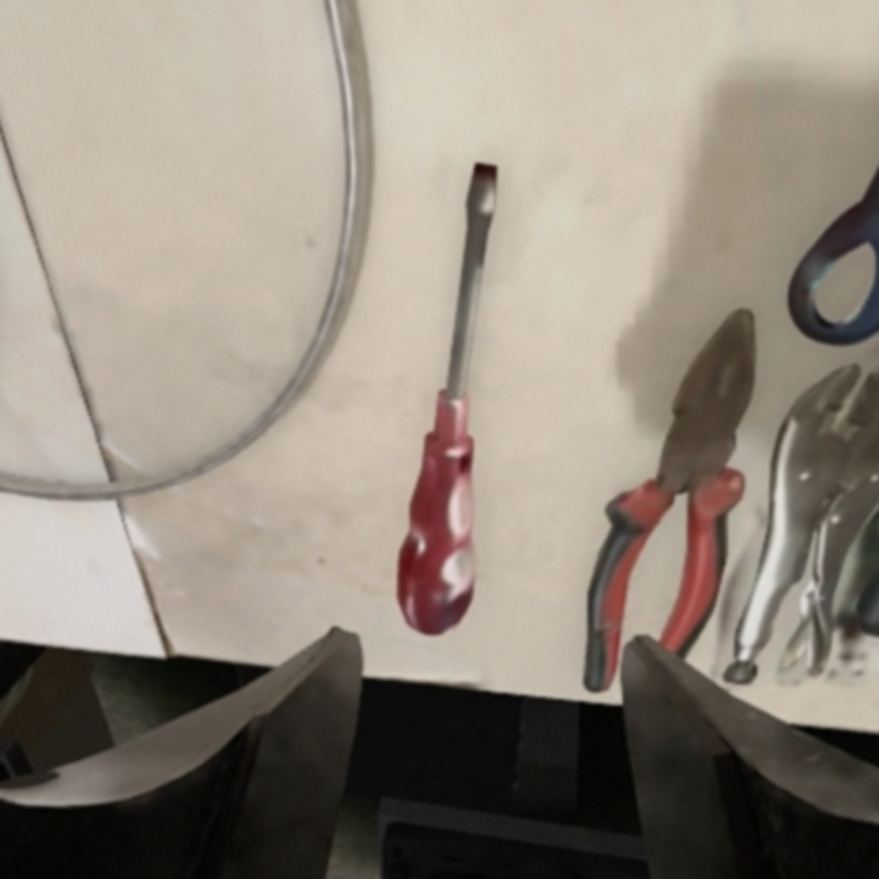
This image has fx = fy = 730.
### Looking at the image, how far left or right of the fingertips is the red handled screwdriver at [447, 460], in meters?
Estimate: 0.017 m left.

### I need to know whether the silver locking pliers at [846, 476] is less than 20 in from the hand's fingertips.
Yes

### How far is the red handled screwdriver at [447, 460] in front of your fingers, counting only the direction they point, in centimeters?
It's 14.0 cm.

